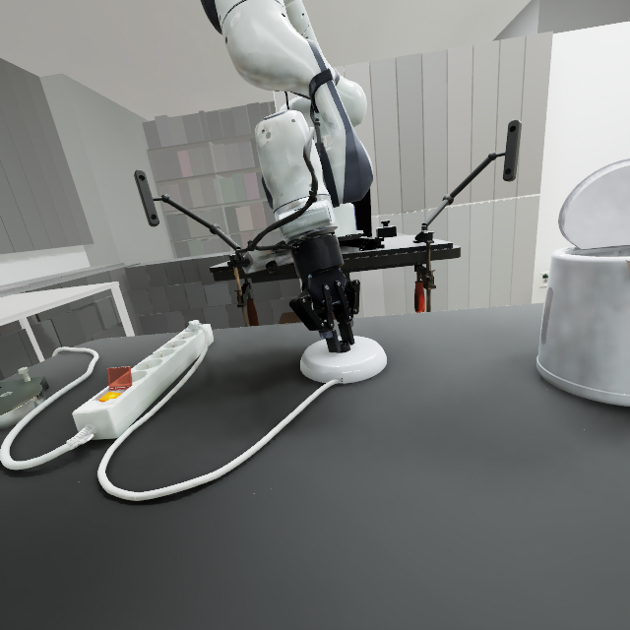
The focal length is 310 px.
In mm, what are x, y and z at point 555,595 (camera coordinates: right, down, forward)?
(140, 163, 181)

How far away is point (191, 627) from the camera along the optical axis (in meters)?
0.187

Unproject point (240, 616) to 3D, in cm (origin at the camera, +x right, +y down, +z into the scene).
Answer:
(-4.5, 18.3, 18.9)

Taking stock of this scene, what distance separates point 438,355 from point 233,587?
0.393 metres

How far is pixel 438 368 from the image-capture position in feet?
1.473

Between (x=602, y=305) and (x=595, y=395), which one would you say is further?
(x=595, y=395)

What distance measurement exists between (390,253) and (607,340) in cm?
53.1

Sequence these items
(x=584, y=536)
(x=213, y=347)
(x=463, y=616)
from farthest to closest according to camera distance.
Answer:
(x=213, y=347) > (x=584, y=536) > (x=463, y=616)

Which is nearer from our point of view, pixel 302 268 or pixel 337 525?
pixel 337 525

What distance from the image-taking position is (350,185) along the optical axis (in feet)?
1.668

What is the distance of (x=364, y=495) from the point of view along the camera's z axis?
0.260m

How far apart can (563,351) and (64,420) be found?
0.647 m

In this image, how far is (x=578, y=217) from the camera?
35.7 cm

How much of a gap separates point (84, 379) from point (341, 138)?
2.005 ft

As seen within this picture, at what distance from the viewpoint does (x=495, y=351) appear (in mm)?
477

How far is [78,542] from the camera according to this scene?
250 mm

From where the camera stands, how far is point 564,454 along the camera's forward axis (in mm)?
276
